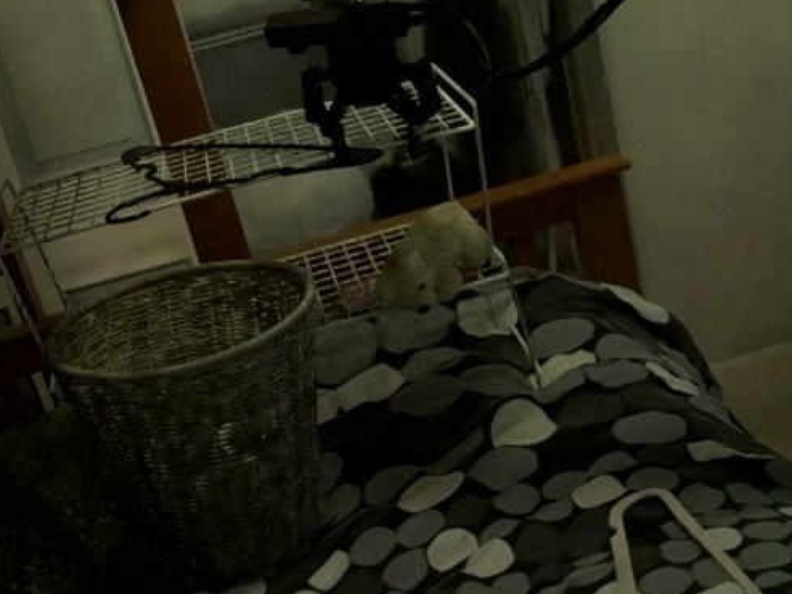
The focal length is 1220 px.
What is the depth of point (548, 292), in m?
1.74
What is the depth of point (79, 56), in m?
2.44
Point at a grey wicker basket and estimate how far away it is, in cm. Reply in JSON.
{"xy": [190, 556], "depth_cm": 123.8}
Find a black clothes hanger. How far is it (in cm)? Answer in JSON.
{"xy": [367, 156], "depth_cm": 131.3}
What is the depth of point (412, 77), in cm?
123.8
